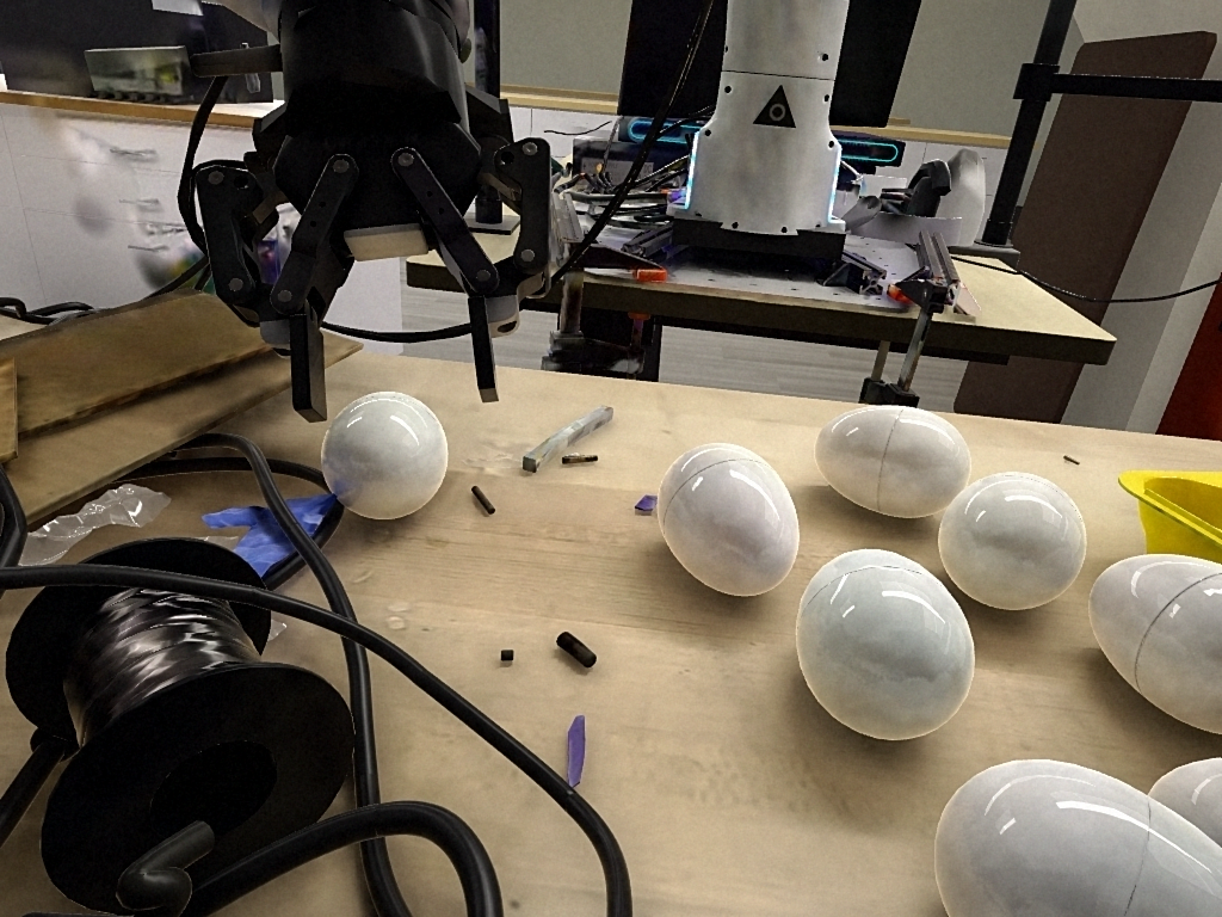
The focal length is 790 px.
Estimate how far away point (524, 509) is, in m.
0.314
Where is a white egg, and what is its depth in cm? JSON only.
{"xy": [394, 438], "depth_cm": 27.4}
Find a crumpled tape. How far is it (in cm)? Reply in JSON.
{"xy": [110, 510], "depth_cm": 26.6}
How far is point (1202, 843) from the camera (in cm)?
14.0
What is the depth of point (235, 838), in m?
0.159
